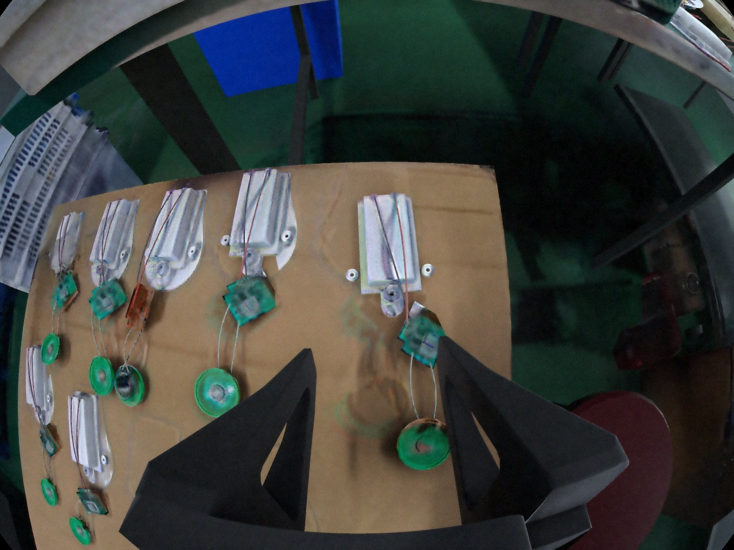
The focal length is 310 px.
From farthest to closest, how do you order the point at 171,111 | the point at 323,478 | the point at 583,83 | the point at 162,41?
the point at 583,83, the point at 171,111, the point at 323,478, the point at 162,41

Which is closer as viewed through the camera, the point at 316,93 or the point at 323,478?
the point at 323,478

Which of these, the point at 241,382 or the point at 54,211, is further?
the point at 54,211

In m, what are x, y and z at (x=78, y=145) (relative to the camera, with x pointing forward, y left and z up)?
(0.591, 0.879, 0.394)

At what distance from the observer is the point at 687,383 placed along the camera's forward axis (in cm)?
46.6

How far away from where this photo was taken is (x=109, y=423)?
6.04 inches

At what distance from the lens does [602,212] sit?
847 mm

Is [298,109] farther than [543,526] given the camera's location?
Yes

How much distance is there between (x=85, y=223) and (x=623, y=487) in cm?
67.8

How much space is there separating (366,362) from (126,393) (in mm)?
162

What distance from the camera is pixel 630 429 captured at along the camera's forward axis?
252mm

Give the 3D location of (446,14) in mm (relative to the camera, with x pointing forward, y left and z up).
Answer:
(1265, -450, 1465)

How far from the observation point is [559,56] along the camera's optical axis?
1148 mm

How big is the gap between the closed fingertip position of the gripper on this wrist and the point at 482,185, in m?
0.145

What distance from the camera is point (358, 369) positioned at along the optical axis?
0.536 feet

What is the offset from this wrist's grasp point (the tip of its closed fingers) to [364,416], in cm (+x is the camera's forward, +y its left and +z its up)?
(4.0, 0.4, -4.6)

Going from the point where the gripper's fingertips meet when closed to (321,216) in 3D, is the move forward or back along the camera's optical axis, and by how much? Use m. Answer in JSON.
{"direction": "forward", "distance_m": 0.079}

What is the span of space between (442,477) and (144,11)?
0.863 feet

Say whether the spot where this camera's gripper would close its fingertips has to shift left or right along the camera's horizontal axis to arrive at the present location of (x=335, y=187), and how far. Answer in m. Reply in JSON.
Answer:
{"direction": "left", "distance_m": 0.025}

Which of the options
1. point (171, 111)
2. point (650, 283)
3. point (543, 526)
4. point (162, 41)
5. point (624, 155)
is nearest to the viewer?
point (543, 526)

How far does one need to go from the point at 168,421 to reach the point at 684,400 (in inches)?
41.29

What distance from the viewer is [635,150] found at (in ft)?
3.083

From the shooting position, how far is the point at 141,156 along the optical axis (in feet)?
3.354

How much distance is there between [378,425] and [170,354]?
13.9 centimetres

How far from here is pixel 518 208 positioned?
33.79 inches

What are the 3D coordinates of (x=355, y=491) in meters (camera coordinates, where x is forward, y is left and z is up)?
(0.141, 0.006, -0.119)

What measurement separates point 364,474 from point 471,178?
0.198m
